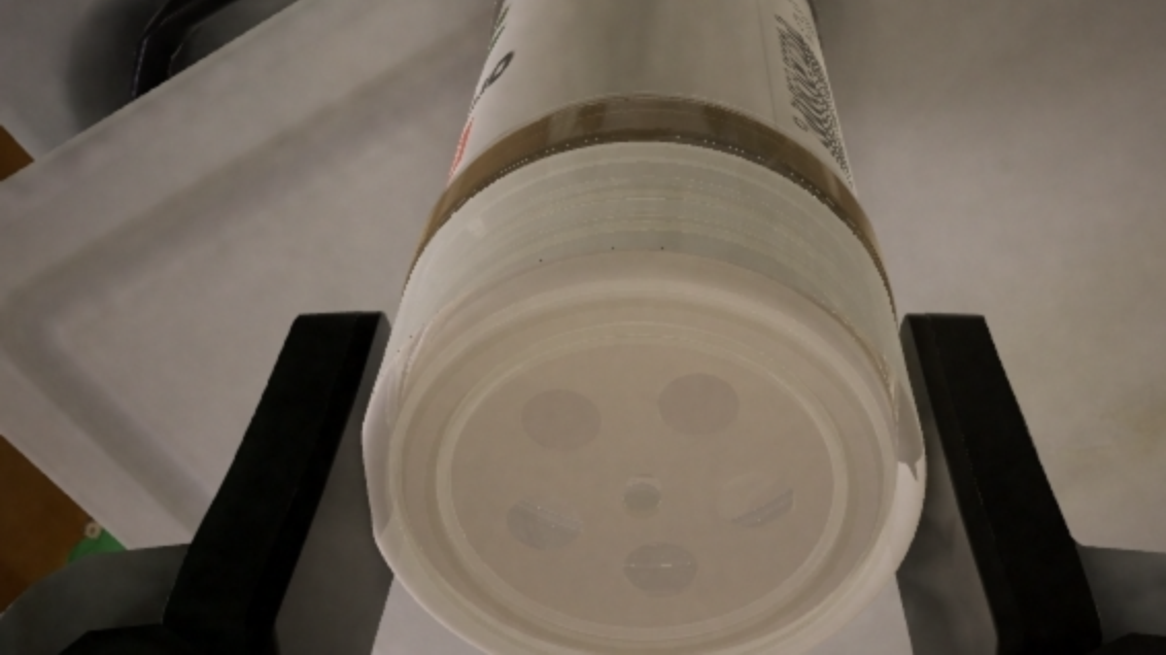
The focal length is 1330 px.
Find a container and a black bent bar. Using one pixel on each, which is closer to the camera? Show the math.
Container: at (596, 472), depth ≈ 10.0 cm
Black bent bar: at (161, 33), depth ≈ 23.7 cm
Compare the depths: 10.0 < 23.7
Closer: container
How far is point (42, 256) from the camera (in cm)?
21.4
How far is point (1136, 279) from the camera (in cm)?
22.1
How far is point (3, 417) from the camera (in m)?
0.231
